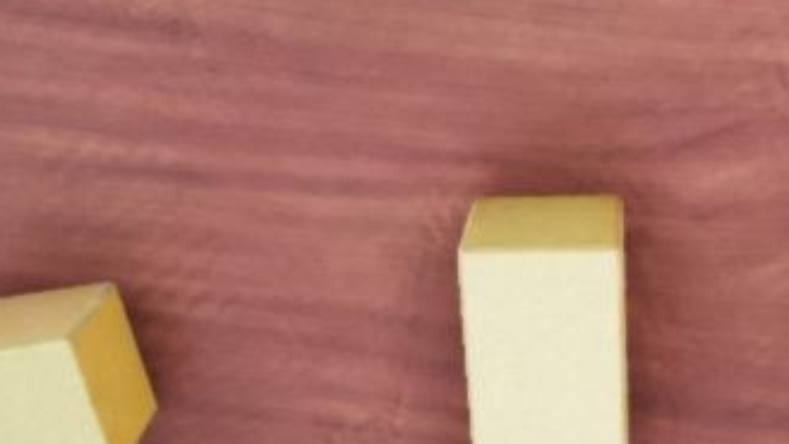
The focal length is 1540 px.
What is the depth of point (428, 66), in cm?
28.6
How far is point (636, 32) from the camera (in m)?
0.283
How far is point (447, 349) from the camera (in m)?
0.314
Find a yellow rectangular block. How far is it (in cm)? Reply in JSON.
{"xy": [535, 332], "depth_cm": 28.0}
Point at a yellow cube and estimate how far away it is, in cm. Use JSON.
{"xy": [51, 363], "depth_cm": 28.4}
